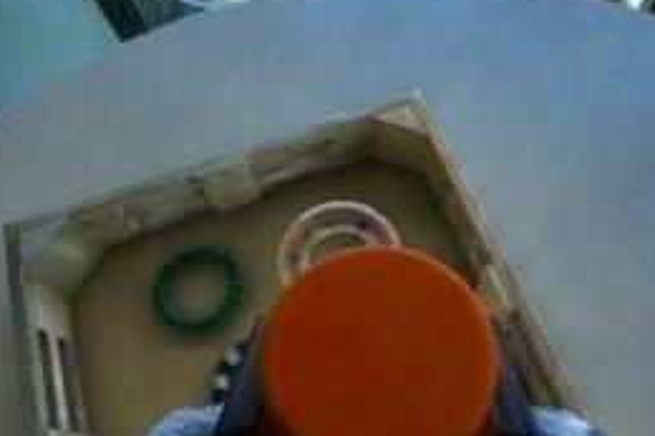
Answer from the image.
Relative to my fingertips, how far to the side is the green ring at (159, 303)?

Left: 14.8 centimetres.

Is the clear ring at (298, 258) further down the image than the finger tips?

No.

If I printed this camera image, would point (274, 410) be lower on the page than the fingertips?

Yes.

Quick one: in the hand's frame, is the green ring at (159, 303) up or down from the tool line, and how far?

Down: 11.9 centimetres.

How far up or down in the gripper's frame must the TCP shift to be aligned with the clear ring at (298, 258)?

Down: 9.1 centimetres.

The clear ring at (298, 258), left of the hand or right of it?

Left.

